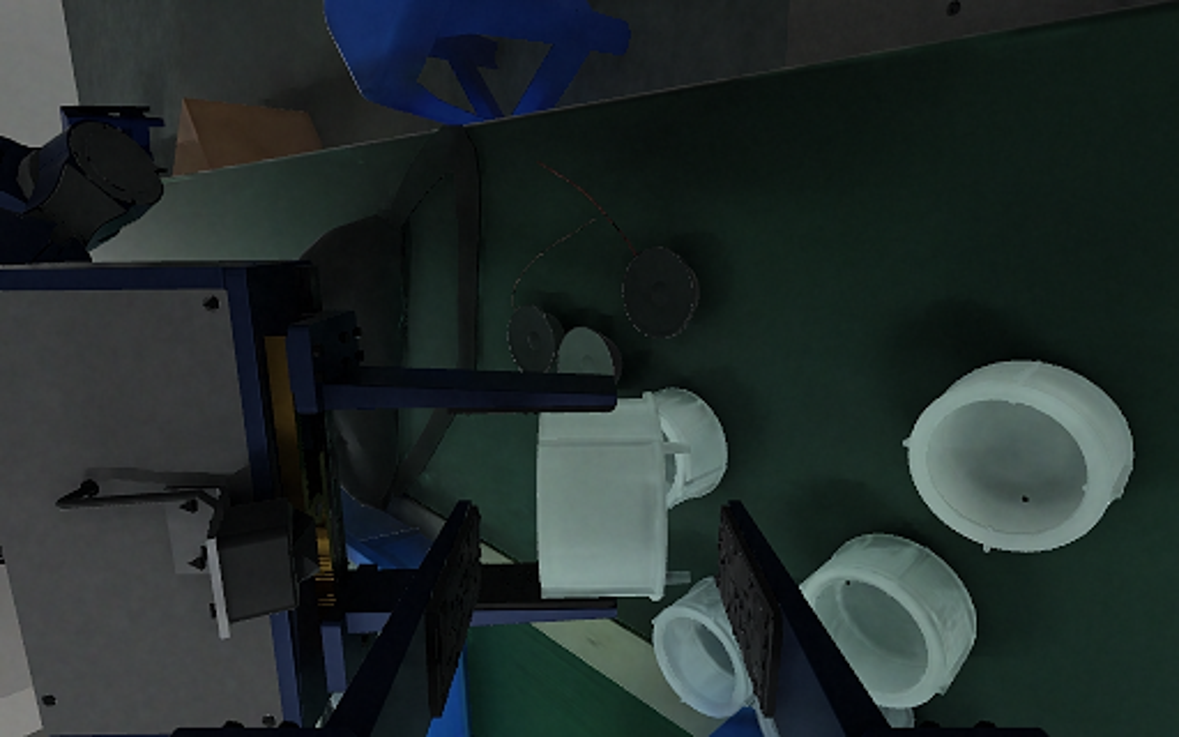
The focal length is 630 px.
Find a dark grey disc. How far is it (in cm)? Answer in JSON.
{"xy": [657, 277], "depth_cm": 35.5}
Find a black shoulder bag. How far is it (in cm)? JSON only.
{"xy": [364, 282], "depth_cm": 56.3}
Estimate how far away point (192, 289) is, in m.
0.17
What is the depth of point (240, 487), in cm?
18.4
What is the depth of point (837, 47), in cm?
66.7
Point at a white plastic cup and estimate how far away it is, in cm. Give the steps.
Pixel: (604, 487)
Opposite edges: (537, 496), (665, 496)
Size in pixels = 665 - 537 = 128 px
Physical size ~ 3.6 cm
Depth = focal length * physical size / size in pixels = 630 * 3.6 / 128 = 17.7 cm
